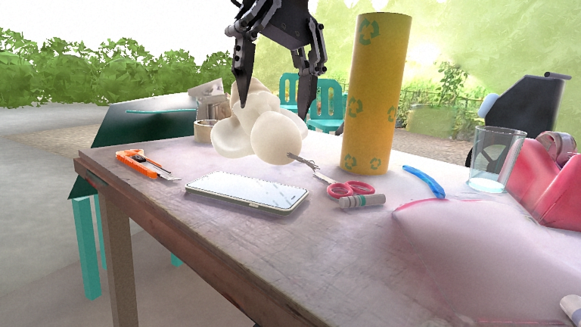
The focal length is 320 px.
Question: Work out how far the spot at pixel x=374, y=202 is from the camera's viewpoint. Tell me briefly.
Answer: About 0.434 meters.

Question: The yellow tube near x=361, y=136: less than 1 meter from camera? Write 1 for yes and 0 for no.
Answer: 1

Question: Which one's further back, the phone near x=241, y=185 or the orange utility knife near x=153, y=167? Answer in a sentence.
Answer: I'd go with the orange utility knife.

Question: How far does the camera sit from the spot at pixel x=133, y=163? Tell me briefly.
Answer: 0.514 meters, roughly.

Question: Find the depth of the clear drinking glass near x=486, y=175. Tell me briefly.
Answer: 0.517 meters or so.

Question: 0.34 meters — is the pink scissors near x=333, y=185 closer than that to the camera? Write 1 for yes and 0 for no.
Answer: 0

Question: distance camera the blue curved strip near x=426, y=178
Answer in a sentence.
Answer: It's about 0.549 meters away.

